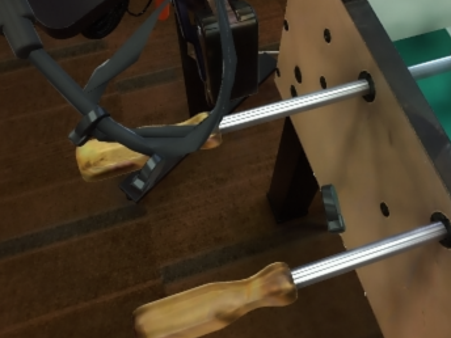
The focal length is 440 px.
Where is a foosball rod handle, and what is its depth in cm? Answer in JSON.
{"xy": [203, 304], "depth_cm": 32.3}
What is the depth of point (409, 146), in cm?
38.6
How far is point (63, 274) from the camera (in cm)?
112.6
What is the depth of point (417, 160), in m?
0.38
